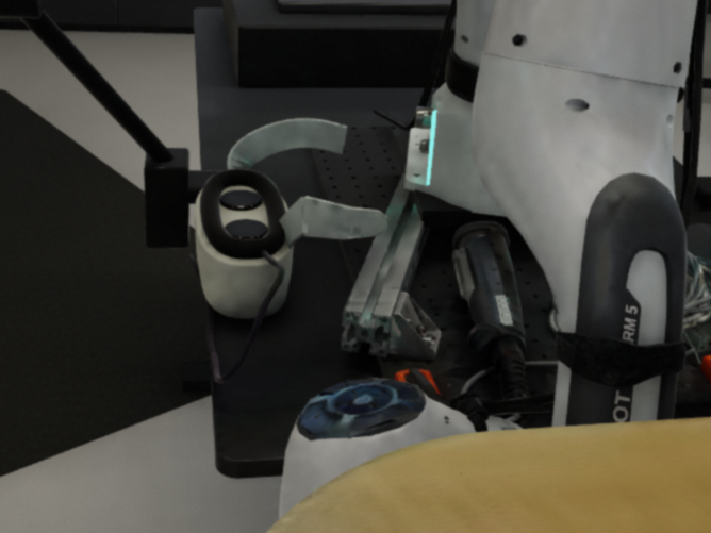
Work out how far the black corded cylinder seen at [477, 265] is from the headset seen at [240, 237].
approx 210 mm

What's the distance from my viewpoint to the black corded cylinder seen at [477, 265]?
It's 976 mm away.

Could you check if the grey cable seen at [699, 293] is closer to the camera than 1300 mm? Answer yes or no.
yes

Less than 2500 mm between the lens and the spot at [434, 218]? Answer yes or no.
yes

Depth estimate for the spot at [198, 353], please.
It's roughly 2196 mm from the lens.

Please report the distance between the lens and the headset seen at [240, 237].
Estimated at 976 mm.

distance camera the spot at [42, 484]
About 1842 mm.

